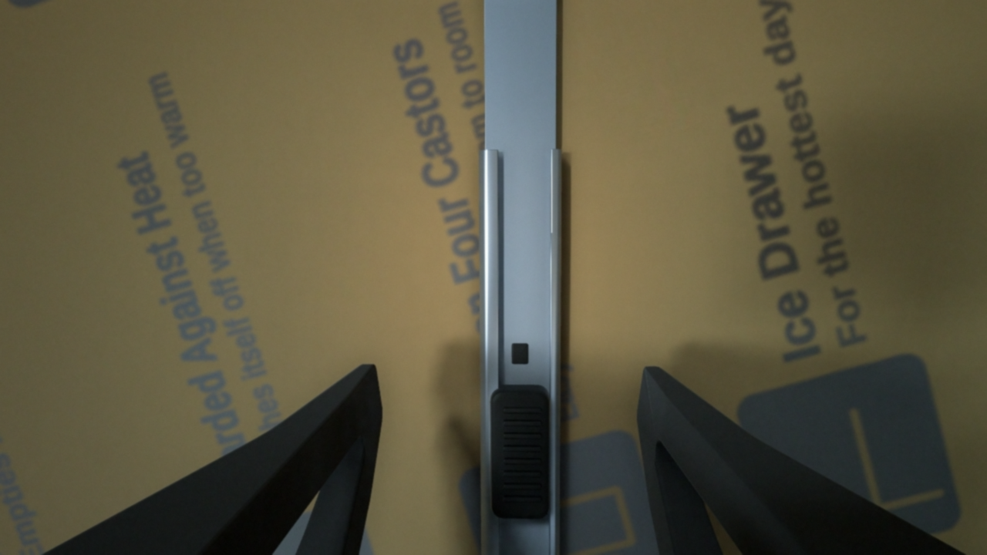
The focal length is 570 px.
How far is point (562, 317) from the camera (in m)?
0.137
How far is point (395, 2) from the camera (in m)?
0.132
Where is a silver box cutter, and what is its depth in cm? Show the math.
Pixel: (519, 177)
Opposite edges: (479, 277), (560, 277)
Apparent size = 560 − 479 = 81 px
Real size ≈ 1.9 cm
Depth = focal length × real size / apparent size = 570 × 1.9 / 81 = 13.4 cm
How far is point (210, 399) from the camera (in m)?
0.142
